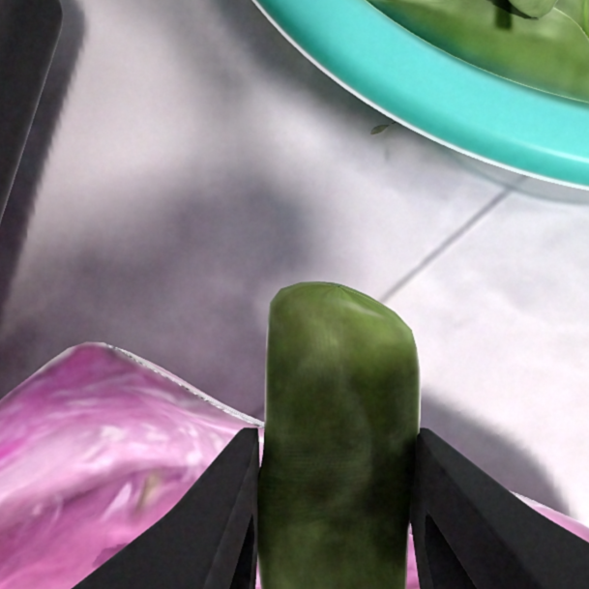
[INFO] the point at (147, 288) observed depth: 367 mm
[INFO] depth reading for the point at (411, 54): 190 mm
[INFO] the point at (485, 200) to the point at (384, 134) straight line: 76 mm
